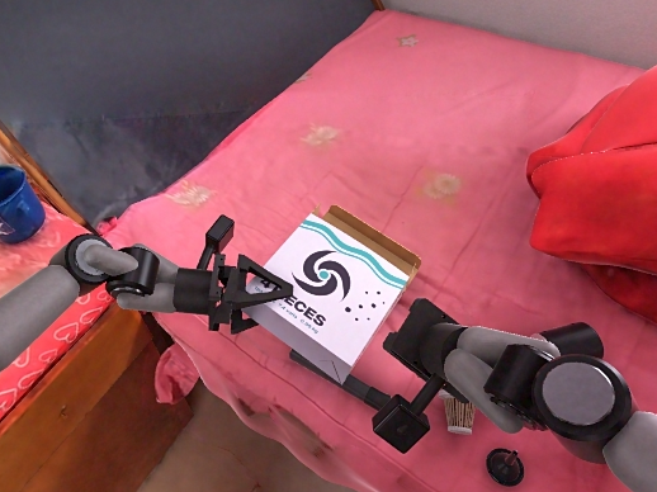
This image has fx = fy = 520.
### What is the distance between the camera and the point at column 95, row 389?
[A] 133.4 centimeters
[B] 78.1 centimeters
[B]

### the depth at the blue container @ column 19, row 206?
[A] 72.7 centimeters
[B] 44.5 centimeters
[A]

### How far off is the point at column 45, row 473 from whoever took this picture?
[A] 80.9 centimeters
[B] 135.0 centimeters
[A]

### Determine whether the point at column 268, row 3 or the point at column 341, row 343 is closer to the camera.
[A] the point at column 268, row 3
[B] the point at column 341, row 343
[B]

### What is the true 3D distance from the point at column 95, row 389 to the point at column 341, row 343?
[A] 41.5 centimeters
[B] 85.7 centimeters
[A]

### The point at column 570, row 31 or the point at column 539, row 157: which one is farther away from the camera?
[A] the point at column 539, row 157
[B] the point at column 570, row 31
[B]

